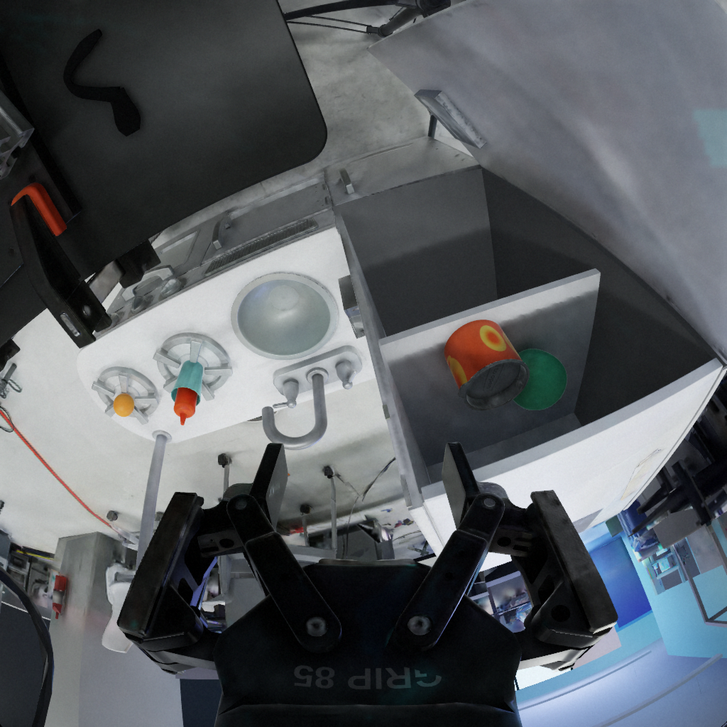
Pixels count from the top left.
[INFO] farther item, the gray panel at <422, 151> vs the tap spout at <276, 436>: gray panel
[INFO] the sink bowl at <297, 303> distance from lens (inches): 23.8
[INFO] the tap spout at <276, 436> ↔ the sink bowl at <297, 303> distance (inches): 9.1
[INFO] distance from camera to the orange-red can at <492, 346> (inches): 11.7
